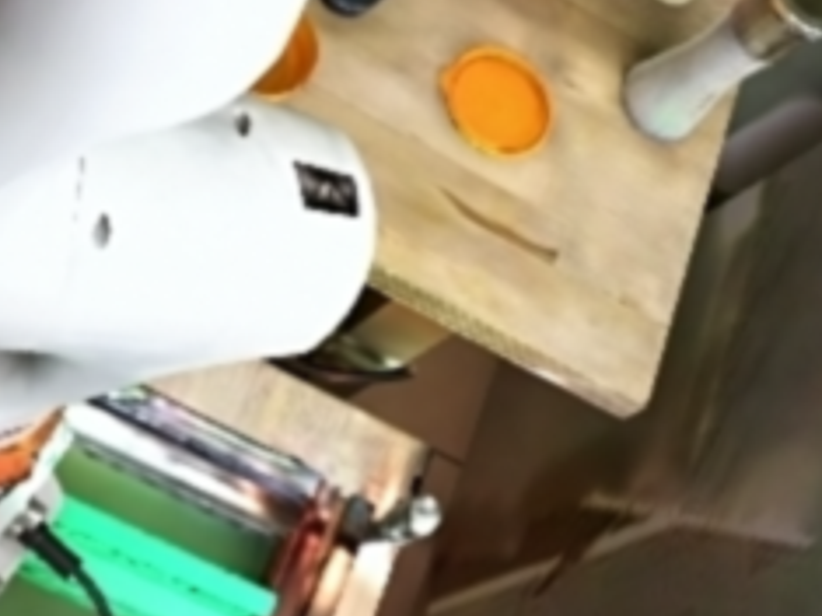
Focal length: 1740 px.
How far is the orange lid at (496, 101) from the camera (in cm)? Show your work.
Real span ≈ 7.9 cm
Endpoints: (455, 60), (538, 142)
Span in the image = √((538 − 455)² + (142 − 60)²) = 117 px
Depth = focal length × real span ÷ span in the image = 1740 × 7.9 ÷ 117 = 117.5 cm
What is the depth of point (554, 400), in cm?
190.1
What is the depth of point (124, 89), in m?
0.535
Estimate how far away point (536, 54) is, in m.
1.213
